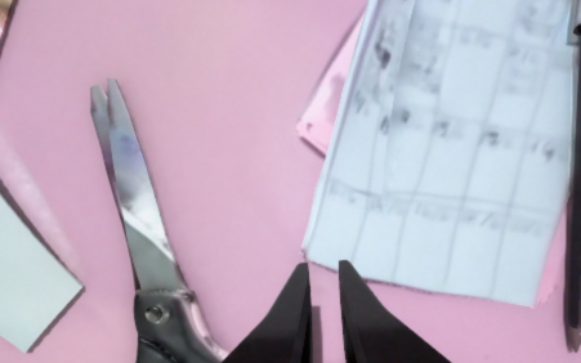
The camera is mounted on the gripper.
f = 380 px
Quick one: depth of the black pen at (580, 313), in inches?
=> 5.8 inches
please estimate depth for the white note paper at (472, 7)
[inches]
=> 6.2 inches
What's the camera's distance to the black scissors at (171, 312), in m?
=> 0.161 metres
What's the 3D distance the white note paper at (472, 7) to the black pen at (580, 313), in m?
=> 0.141 metres
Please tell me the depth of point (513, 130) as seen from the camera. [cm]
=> 15.6 centimetres
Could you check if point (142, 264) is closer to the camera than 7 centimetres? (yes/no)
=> no
